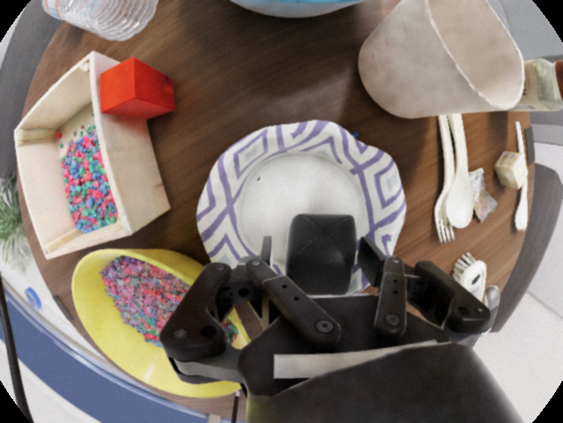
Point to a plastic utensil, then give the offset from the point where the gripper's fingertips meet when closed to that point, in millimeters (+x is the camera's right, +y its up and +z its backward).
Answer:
(449,171), offset (126, 61, 8)

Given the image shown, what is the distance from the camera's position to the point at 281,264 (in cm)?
19.3

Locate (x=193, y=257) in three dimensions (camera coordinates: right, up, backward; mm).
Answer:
(-80, -42, -193)

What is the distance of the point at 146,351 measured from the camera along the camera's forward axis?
18.6cm

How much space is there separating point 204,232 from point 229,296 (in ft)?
0.178

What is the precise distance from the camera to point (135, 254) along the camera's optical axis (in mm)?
119

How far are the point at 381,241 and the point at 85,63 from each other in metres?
0.254

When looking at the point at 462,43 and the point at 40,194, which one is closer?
the point at 462,43

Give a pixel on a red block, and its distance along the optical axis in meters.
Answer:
[128, 96], 0.099 meters

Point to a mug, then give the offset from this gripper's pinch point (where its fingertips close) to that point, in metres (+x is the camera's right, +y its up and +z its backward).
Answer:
(442, 61), offset (0.042, 0.089, 0.106)

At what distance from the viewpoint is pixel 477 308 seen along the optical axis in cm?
6.8

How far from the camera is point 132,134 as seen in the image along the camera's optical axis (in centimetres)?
13.6

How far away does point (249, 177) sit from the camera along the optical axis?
17.3cm

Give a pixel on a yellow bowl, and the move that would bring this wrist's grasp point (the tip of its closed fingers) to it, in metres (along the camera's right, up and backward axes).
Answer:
(106, 330), offset (-0.208, -0.098, 0.008)

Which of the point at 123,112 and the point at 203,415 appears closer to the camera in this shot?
the point at 123,112

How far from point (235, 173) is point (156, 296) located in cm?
13.6

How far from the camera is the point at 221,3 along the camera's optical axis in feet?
0.427

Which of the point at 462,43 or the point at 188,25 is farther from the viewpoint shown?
the point at 188,25

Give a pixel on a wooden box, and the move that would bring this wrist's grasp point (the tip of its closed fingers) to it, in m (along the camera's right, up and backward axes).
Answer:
(77,107), offset (-0.221, 0.125, 0.033)

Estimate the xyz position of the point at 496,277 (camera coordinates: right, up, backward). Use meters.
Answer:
(0.317, -0.097, -0.215)

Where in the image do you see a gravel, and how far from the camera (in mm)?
(88, 177), 156 mm

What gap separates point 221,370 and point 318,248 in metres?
0.097

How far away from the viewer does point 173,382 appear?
17.5cm
